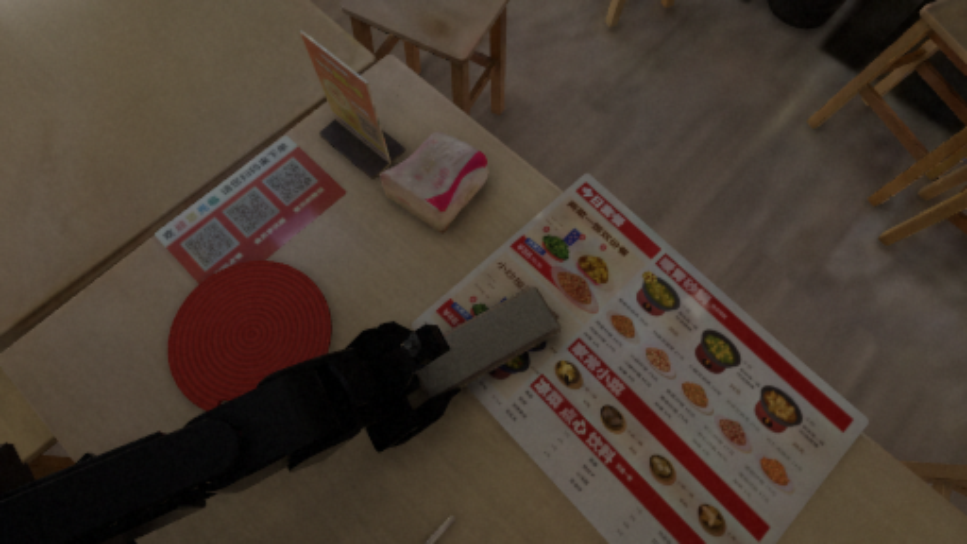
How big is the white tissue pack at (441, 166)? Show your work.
Physical span ≈ 10.4 cm
Opposite edges: (407, 209), (462, 141)
Span in pixels = √((462 − 407)² + (209 − 141)²) = 87 px
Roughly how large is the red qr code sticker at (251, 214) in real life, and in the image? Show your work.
Physical span ≈ 20.0 cm
Opposite edges: (183, 266), (318, 164)
Span in pixels = √((318 − 183)² + (266 − 164)²) = 169 px
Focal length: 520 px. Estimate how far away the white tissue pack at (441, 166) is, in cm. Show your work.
Depth = focal length × physical span ÷ span in pixels = 520 × 10.4 ÷ 87 = 62.2 cm
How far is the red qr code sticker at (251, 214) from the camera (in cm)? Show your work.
Depth = focal length × physical span ÷ span in pixels = 520 × 20.0 ÷ 169 = 61.5 cm
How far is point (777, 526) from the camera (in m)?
0.533
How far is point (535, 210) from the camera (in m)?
0.651
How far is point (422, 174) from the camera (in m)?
0.597
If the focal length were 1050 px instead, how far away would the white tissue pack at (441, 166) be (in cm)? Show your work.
Depth = focal length × physical span ÷ span in pixels = 1050 × 10.4 ÷ 87 = 125.5 cm
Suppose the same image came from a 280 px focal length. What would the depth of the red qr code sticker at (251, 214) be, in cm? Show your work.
Depth = focal length × physical span ÷ span in pixels = 280 × 20.0 ÷ 169 = 33.1 cm
